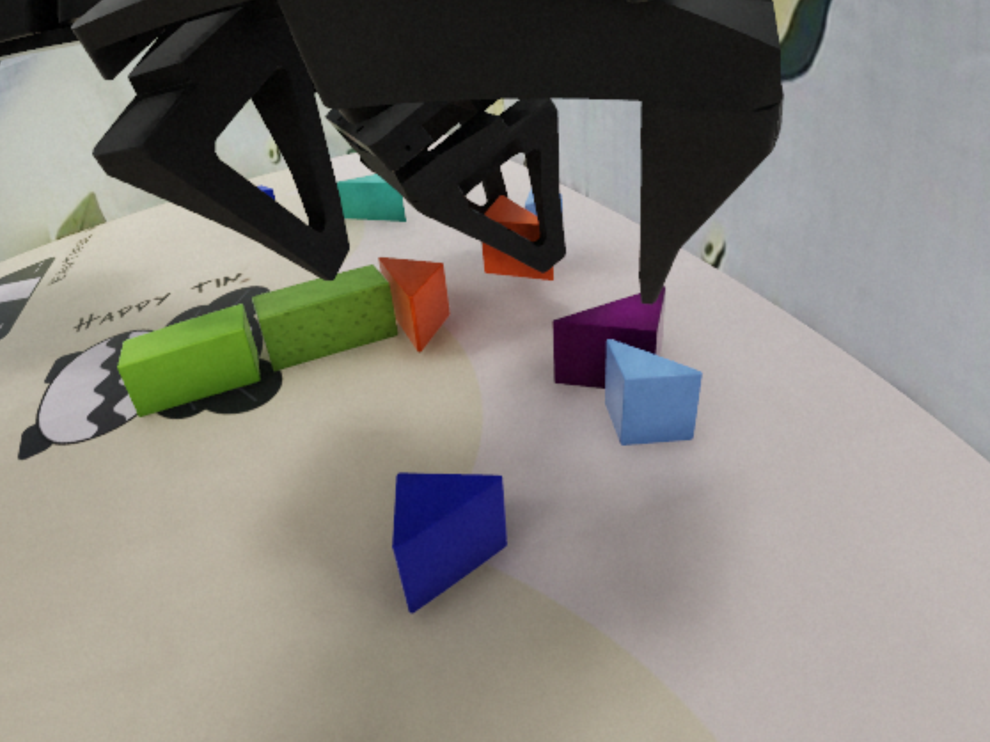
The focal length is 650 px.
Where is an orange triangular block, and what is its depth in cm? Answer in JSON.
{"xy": [426, 300], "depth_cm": 27.9}
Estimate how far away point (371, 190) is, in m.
0.42
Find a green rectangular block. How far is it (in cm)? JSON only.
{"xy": [304, 331], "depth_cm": 27.9}
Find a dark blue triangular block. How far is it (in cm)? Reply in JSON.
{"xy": [444, 520], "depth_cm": 16.2}
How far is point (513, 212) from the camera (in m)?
0.29
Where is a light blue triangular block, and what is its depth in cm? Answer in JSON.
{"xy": [648, 409], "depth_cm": 20.4}
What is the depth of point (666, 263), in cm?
12.2
